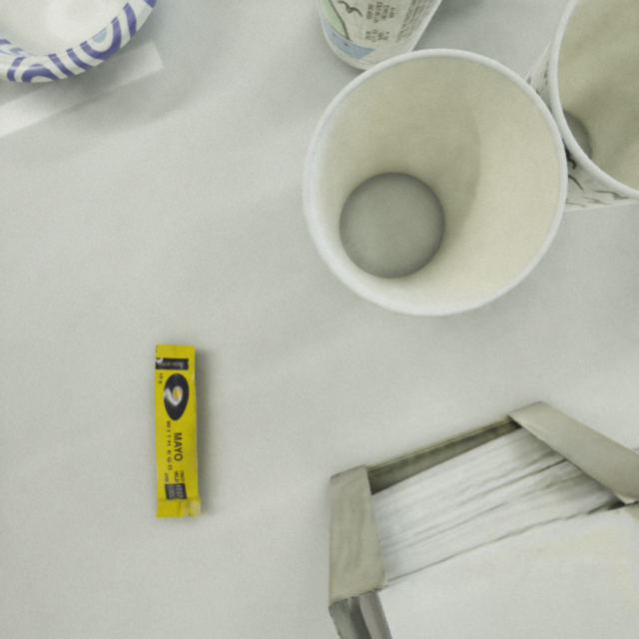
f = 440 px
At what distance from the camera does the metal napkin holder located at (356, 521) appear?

21.0 centimetres.

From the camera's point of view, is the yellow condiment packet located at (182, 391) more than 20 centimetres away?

Yes.

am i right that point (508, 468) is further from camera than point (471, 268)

Yes.

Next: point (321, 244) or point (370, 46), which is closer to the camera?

Point (321, 244).

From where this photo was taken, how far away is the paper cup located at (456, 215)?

23.2 centimetres.

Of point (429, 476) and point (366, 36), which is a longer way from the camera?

Point (429, 476).

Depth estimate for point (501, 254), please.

17.1 centimetres.

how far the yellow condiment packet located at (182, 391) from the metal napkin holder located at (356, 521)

12.4 centimetres.

